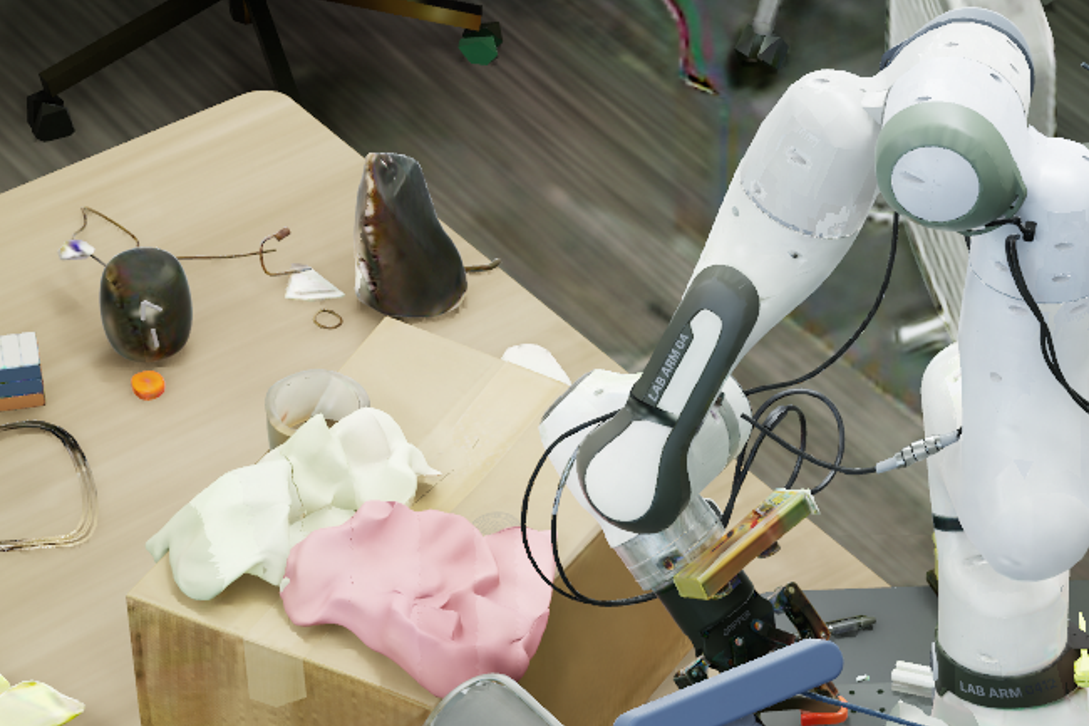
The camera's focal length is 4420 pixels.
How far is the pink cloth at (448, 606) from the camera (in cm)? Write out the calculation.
True span ~ 23.7 cm
Opposite edges: (285, 572), (545, 626)
Apparent span = sqrt((545 - 285)**2 + (626 - 572)**2) = 266 px
Distance = focal length * true span / apparent span = 4420 * 23.7 / 266 = 393.8 cm
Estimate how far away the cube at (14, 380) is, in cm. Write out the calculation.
True span ~ 7.8 cm
Opposite edges: (8, 335), (18, 408)
Apparent span = sqrt((18 - 8)**2 + (408 - 335)**2) = 74 px
Distance = focal length * true span / apparent span = 4420 * 7.8 / 74 = 465.9 cm
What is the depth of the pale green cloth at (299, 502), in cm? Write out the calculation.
True span ~ 25.4 cm
Opposite edges: (176, 583), (403, 435)
Apparent span = sqrt((403 - 176)**2 + (583 - 435)**2) = 271 px
Distance = focal length * true span / apparent span = 4420 * 25.4 / 271 = 414.3 cm
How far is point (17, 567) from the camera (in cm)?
440.0
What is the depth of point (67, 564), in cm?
440.3
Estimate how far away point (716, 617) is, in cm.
373.9
